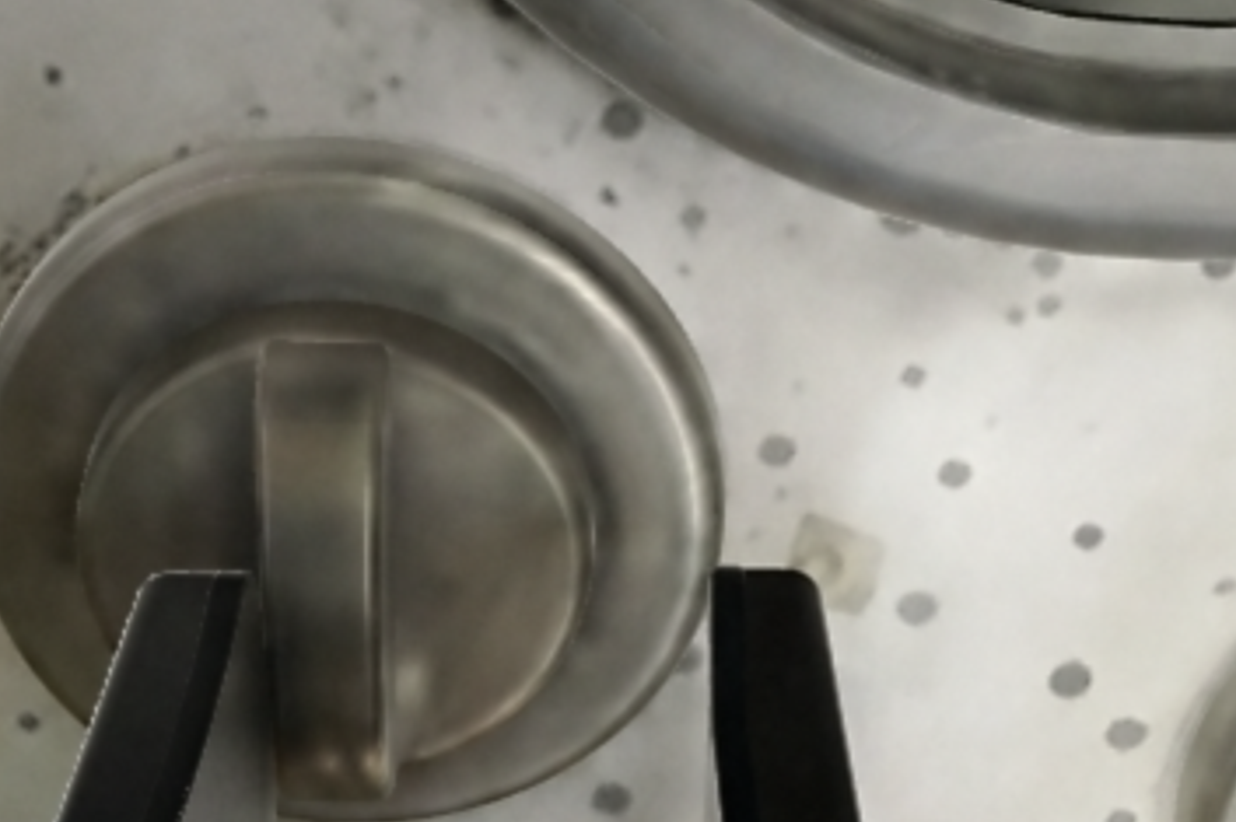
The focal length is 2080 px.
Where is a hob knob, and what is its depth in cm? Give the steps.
Position in the image: (467, 543)
Edges: (141, 367), (534, 695)
Size in the image = sqrt((534 - 141)**2 + (695 - 367)**2) = 512 px
Actual size ~ 3.5 cm
Distance from the camera = focal length * actual size / size in the image = 2080 * 3.5 / 512 = 14.2 cm
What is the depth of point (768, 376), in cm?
14.6
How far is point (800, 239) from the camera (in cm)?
14.1
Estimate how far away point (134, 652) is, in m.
0.114
